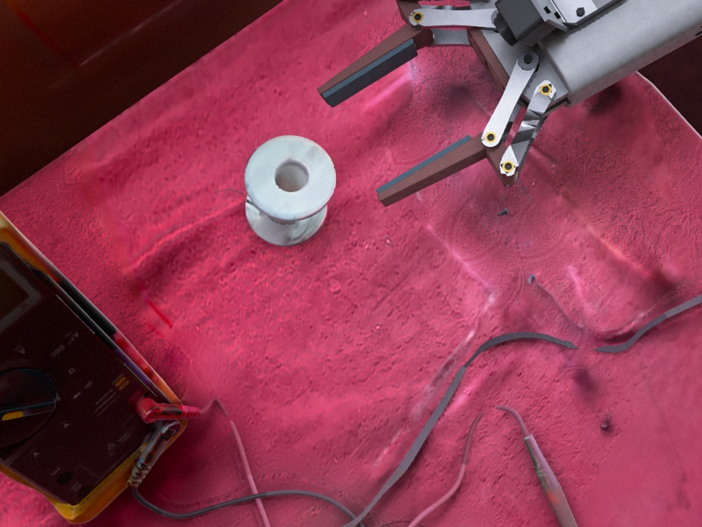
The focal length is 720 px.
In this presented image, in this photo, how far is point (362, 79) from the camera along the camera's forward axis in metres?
0.41

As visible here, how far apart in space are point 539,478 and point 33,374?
296mm

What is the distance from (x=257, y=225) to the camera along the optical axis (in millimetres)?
465

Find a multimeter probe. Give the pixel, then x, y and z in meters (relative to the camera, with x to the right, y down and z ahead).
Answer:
(555, 500), at (0.124, 0.143, 0.437)

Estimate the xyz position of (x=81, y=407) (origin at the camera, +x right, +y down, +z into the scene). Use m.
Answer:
(-0.133, 0.071, 0.356)

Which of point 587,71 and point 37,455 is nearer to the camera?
point 37,455

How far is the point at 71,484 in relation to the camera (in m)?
0.38

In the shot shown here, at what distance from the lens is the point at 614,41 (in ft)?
1.22

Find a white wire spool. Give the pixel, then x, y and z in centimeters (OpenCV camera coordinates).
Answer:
(282,185), at (-4.3, -4.9, 45.7)

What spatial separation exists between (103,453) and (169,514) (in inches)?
2.31

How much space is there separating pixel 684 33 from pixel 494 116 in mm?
105

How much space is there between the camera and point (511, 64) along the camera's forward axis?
0.39m

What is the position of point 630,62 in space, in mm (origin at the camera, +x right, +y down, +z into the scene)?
(145, -105, 376)

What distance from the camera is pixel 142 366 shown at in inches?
15.18

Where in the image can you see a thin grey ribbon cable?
(421, 438)

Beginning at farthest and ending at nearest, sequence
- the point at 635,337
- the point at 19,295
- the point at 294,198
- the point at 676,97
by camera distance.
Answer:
the point at 676,97, the point at 635,337, the point at 294,198, the point at 19,295

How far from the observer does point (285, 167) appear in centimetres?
42.9

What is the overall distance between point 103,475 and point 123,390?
5.5cm

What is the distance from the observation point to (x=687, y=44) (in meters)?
1.47

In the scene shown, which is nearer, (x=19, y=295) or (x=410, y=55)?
(x=19, y=295)
